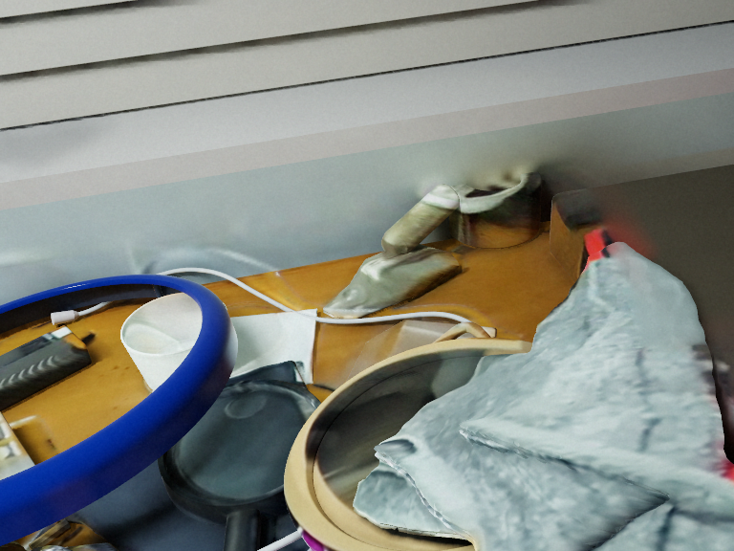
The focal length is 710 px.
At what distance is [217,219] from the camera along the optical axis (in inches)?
21.18

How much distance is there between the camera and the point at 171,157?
50.6 centimetres

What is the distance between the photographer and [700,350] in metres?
0.358

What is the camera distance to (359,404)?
1.263 feet

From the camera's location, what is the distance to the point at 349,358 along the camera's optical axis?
1.518 ft

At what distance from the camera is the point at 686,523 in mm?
264

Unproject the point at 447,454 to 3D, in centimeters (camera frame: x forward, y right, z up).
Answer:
(30.1, 3.4, -7.6)

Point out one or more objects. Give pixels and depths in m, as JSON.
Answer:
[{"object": "white cable", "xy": [203, 271], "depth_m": 0.548}, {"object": "blue ring", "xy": [138, 434], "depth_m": 0.335}]

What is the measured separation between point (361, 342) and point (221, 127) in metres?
0.205

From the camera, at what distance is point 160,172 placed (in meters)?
0.510

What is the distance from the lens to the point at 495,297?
1.661ft

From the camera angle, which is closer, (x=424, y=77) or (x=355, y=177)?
(x=355, y=177)

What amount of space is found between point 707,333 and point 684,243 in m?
0.096

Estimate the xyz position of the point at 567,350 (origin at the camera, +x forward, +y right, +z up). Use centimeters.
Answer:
(35.9, 10.1, -3.8)

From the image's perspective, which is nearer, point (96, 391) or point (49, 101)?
point (96, 391)

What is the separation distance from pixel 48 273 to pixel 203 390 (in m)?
0.233

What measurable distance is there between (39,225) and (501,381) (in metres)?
0.356

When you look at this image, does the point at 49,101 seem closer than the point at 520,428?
No
